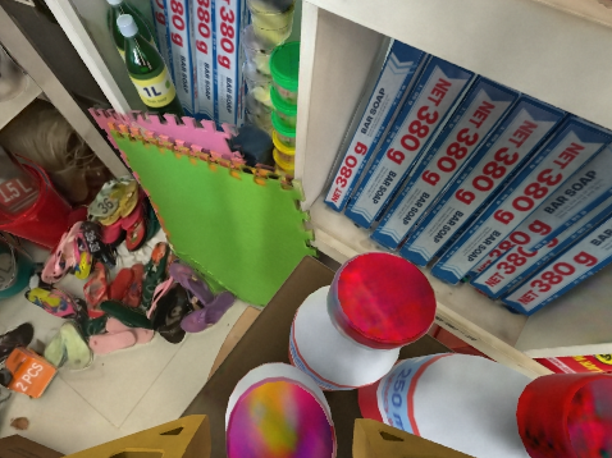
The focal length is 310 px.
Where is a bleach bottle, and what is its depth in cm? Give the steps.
Pixel: (270, 421)
Edge pixels: (225, 436), (335, 436)
Span in pixels = 335 − 225 = 110 px
Physical span ≈ 2.6 cm
Depth = focal length × physical span / span in pixels = 310 × 2.6 / 110 = 7.3 cm
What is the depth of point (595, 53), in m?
0.197
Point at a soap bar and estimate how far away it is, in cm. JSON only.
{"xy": [352, 163], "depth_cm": 63.7}
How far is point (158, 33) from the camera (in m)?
0.739
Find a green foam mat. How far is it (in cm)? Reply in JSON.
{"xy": [246, 247], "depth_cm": 87.0}
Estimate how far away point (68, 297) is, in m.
1.187
